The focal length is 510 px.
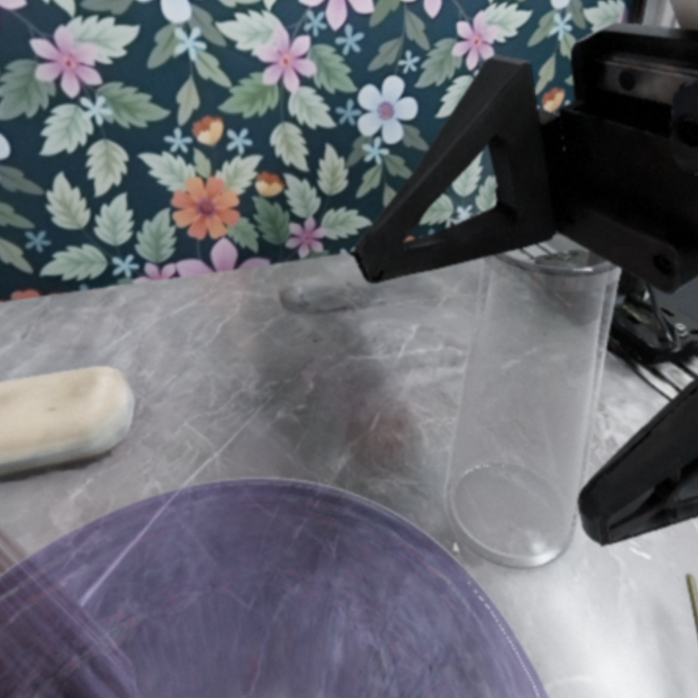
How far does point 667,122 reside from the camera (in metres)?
0.138

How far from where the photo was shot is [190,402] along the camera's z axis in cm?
46.0

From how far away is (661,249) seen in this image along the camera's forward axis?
14.1 centimetres

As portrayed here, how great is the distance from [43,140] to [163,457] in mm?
429

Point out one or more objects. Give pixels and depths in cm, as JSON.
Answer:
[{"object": "beige rounded block", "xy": [83, 415], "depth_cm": 38.9}]

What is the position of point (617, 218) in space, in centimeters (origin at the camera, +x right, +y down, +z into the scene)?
(8.4, -4.1, 15.1)

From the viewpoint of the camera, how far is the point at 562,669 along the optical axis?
28.0 centimetres

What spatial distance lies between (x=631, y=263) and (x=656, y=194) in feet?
0.083

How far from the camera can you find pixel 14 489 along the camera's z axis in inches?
15.50

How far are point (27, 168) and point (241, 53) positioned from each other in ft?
0.942

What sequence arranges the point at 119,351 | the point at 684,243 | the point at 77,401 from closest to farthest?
the point at 684,243, the point at 77,401, the point at 119,351

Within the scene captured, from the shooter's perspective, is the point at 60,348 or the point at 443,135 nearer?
the point at 443,135

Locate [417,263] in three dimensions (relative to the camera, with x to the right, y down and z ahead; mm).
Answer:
(23, -29, 166)

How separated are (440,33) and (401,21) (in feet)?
0.190

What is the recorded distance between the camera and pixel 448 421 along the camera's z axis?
42.7cm

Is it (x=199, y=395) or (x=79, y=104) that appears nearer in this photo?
(x=199, y=395)

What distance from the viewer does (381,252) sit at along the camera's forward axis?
0.157 metres

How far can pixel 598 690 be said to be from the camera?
0.890 feet
